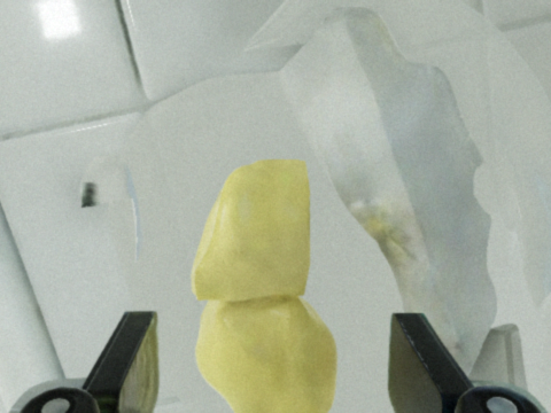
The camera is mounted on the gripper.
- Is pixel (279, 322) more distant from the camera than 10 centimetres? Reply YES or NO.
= YES
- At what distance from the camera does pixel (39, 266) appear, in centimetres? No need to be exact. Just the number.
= 20
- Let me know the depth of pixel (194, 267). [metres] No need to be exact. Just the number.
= 0.18
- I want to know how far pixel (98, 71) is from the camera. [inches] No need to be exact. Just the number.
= 7
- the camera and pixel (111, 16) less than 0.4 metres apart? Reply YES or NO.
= YES
